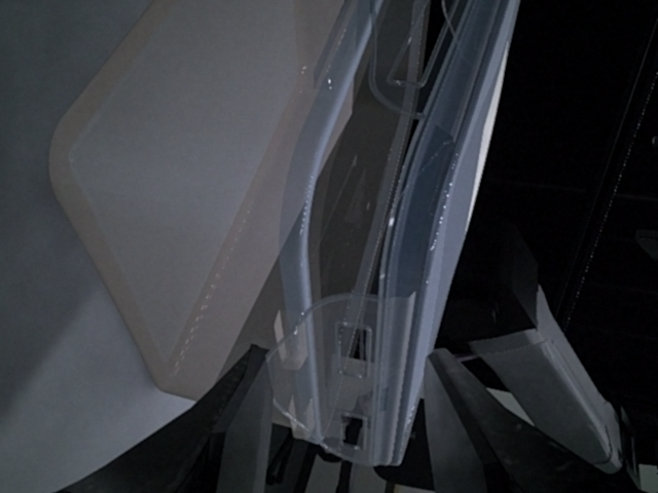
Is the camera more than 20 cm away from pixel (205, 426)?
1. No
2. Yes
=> 1.
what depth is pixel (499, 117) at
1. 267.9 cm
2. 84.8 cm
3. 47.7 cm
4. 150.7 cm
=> 4.
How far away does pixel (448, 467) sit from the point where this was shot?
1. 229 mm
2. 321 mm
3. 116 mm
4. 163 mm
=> 3.
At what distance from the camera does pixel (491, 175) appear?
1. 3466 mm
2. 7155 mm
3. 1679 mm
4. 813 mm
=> 3.
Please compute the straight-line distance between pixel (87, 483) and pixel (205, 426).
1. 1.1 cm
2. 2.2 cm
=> 2.
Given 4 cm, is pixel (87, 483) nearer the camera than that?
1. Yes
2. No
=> 2.
